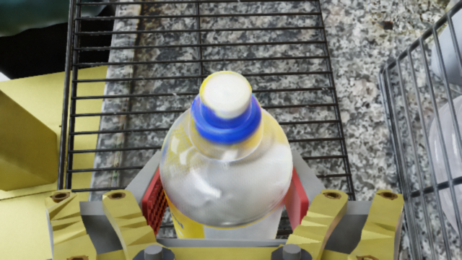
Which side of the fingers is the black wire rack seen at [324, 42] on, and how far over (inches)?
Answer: 4.5 right
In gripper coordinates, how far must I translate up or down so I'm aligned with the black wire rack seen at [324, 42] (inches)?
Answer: 2.1 up
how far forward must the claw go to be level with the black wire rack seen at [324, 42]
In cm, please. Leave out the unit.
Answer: 28.8
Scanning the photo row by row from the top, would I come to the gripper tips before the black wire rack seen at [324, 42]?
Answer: no
